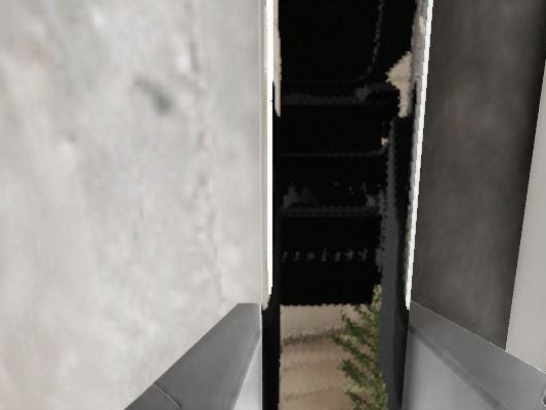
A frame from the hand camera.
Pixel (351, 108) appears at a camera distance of 3.1 inches.
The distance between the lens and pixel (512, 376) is 3.0 inches.
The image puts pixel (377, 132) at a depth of 3.2 inches.
